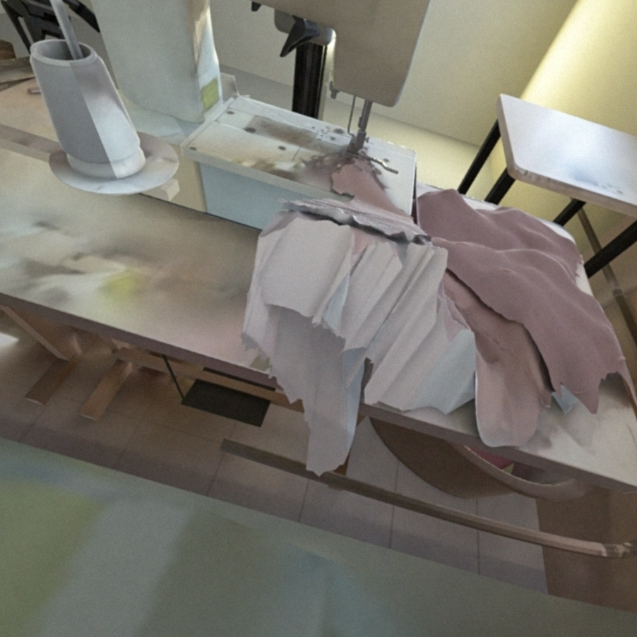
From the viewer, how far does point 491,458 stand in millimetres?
982

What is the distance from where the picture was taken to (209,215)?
0.516 meters

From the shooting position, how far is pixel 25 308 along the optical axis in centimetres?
40.6

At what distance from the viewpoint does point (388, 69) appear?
1.183 feet

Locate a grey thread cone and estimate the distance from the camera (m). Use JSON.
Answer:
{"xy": [73, 99], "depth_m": 0.192}

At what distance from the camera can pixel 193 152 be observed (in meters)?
0.431

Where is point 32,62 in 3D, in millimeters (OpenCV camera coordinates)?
(-157, -140, 184)

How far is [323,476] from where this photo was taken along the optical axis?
638 mm

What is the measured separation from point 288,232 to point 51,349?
3.909ft

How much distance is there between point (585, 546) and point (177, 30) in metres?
1.158

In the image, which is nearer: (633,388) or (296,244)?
(296,244)

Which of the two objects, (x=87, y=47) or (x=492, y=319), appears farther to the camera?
(x=492, y=319)

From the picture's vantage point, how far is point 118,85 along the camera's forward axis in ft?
1.492

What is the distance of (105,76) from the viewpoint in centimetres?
19.8

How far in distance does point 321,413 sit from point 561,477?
966 mm

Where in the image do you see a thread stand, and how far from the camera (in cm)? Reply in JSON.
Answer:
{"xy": [32, 145], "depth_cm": 25.3}

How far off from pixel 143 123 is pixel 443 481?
117.7cm

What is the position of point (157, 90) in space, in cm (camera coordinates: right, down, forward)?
(-21.5, -30.5, 44.1)

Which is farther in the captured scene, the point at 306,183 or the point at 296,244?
the point at 306,183
